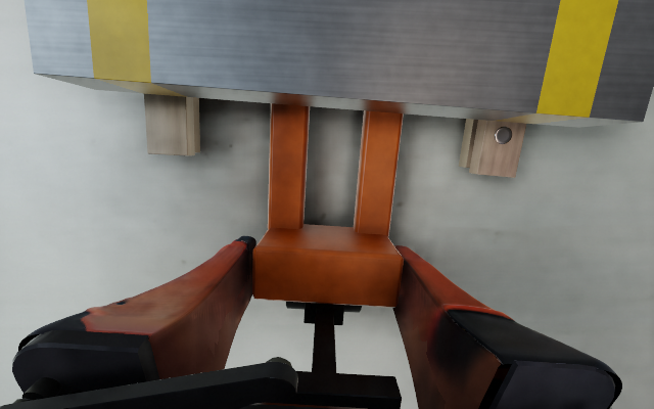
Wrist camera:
The estimated depth of the pallet jack at (343, 259) from the camera is 0.099 meters.
The camera sees the plain wooden stick at (177, 140) at a depth of 0.115 meters.
The spot at pixel (636, 397) lies at roughly 0.162 meters from the camera.
Between the spot at pixel (589, 121) and the spot at pixel (44, 84), the one lying at greater depth is the spot at pixel (44, 84).
When the spot at pixel (499, 292) and the spot at pixel (554, 41) are compared by distance to the camera, the closer is the spot at pixel (554, 41).
From where the picture was taken, the spot at pixel (342, 70) is about 0.087 meters away.
